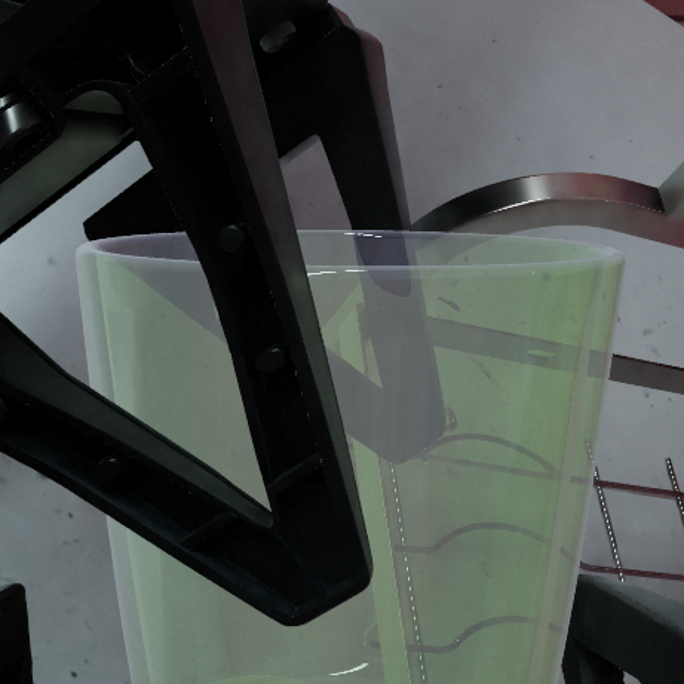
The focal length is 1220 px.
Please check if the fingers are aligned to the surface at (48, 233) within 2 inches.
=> no
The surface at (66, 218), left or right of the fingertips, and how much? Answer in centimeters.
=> left by 9.3 centimeters
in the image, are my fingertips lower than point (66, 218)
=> yes
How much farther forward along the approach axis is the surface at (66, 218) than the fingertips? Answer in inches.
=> 11.1 inches
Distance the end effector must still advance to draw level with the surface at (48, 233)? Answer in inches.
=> 10.7 inches
